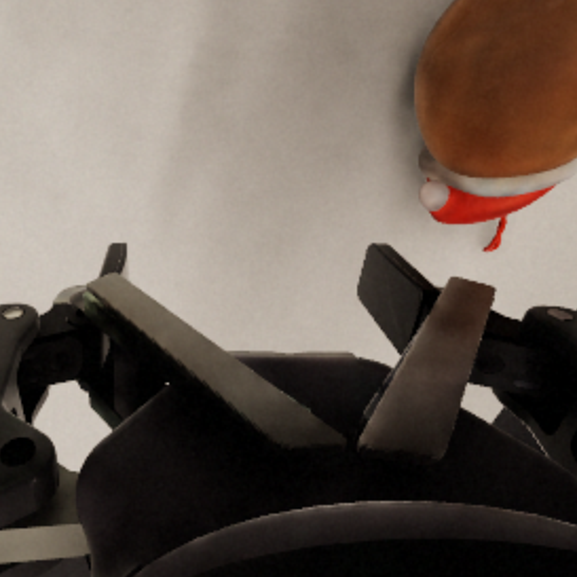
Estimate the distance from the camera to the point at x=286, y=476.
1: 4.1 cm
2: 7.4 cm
2
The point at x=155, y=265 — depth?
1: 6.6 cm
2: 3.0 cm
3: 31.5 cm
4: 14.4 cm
3
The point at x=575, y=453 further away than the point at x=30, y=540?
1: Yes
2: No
1
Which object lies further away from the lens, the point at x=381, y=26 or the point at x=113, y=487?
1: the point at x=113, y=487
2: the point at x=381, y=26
2
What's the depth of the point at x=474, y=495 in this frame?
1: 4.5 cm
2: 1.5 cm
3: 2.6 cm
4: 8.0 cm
4
